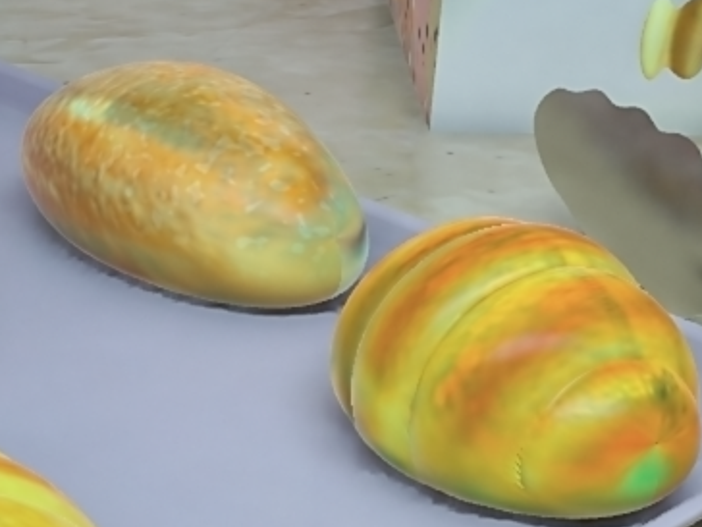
In the real world, how wide is the oval bread seen at (215, 141) in cm? -> For the oval bread seen at (215, 141), the width is 5.8 centimeters.
